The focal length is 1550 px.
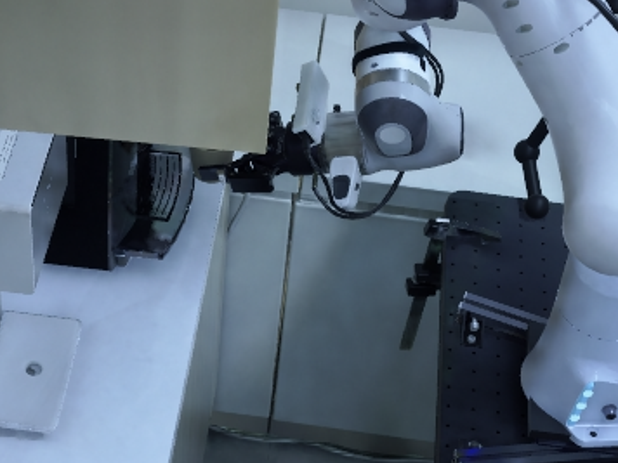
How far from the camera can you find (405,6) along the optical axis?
157.0cm

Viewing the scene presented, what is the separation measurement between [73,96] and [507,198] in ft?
3.35

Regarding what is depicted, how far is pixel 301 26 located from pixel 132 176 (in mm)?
791

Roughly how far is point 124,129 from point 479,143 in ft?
4.45

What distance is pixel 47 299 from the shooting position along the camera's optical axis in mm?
2041

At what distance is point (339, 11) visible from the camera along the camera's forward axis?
2.76m

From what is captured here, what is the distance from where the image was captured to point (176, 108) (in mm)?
1245

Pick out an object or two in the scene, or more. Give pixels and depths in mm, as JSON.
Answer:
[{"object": "coffee machine tray", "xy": [150, 234], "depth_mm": 2079}, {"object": "slotted drip tray", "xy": [151, 158], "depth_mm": 2187}, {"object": "flat rectangular plate", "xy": [7, 380], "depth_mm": 1906}]

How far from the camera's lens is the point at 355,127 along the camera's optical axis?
79.78 inches

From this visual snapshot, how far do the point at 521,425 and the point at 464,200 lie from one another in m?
0.39

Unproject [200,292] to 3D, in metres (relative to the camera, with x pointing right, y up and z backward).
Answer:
(-0.145, -0.081, -2.075)

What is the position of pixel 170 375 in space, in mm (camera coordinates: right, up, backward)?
(-175, -183, -1968)

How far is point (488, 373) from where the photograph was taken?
191.8 centimetres

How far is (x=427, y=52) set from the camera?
6.500ft

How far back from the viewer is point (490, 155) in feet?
8.29

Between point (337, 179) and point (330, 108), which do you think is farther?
point (330, 108)

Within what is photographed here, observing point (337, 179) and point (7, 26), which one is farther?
point (337, 179)
